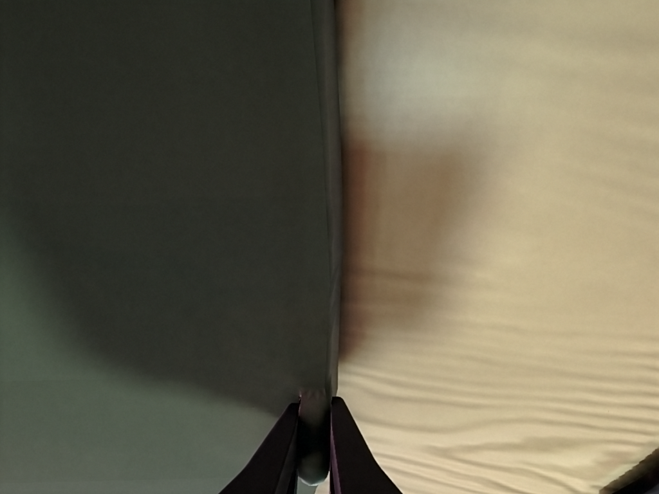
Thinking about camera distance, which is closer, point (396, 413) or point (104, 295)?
point (104, 295)

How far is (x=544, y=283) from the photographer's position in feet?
0.330

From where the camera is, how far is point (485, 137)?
3.05 inches

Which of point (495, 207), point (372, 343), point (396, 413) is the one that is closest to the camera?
point (495, 207)

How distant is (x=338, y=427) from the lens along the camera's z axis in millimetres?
82

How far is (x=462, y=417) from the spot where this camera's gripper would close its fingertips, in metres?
0.066

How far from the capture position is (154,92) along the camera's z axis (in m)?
0.061

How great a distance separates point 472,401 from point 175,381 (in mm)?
103

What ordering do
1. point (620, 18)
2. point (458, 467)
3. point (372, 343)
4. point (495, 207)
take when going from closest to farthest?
point (620, 18) → point (495, 207) → point (372, 343) → point (458, 467)

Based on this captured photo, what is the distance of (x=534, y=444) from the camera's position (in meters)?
0.149

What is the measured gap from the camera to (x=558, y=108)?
0.074 metres

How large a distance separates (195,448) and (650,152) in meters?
0.159

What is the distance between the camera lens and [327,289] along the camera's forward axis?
3.41 inches

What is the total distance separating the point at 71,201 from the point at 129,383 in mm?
64

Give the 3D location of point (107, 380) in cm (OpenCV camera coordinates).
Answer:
(-6.7, 4.0, 10.8)

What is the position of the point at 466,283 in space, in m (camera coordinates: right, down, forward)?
(0.038, 0.010, 0.100)

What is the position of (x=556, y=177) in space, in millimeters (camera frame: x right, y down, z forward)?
(52, -16, 83)

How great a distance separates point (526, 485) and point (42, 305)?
209mm

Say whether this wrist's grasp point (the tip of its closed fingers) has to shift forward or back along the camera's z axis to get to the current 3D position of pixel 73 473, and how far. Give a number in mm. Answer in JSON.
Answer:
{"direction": "forward", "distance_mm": 32}

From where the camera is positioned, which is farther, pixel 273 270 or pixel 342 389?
pixel 342 389

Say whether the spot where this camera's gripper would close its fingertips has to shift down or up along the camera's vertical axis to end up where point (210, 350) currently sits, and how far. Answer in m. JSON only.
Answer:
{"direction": "up", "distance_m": 0.021}

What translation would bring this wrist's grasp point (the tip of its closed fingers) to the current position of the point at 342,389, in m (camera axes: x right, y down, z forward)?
(0.009, 0.001, 0.022)

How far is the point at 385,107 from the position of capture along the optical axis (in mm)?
74

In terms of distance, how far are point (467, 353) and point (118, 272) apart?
10.4cm

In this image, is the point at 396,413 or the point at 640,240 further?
the point at 396,413

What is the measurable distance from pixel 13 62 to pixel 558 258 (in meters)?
0.123

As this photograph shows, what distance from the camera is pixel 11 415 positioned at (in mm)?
116
